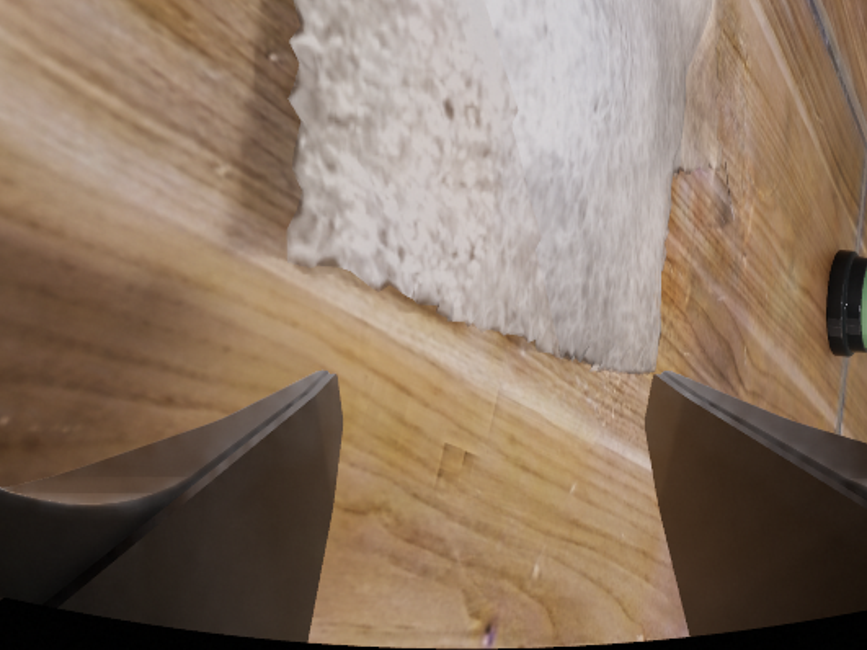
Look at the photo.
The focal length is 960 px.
range to point x=28, y=446 from gripper tips (millimeters)	101
point x=475, y=570 side-to-side offset from the gripper axis (millimeters; positive means left)	1
point x=97, y=218 horizontal offset from tool tip (millimeters; count left as positive)	79
point x=475, y=570 along-axis offset from the jaw tips (millimeters)	81
forward reach from the gripper tips to point x=97, y=218 (millimeters)	59
